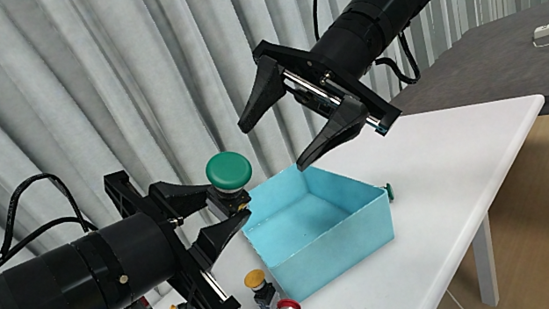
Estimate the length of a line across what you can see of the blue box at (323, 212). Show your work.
True size ≈ 27.5 cm
Edge pixels: (260, 256), (367, 183)
Size in pixels = √((367 - 260)² + (256 - 183)²) = 130 px
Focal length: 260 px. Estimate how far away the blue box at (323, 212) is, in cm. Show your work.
Distance from the camera = focal length × true size / size in pixels = 260 × 27.5 / 130 = 55.0 cm
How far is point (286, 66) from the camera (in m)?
0.274
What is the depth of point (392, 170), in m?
0.646
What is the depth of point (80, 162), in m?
0.481
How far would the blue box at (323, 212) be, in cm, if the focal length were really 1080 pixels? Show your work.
Distance from the camera = focal length × true size / size in pixels = 1080 × 27.5 / 130 = 228.5 cm
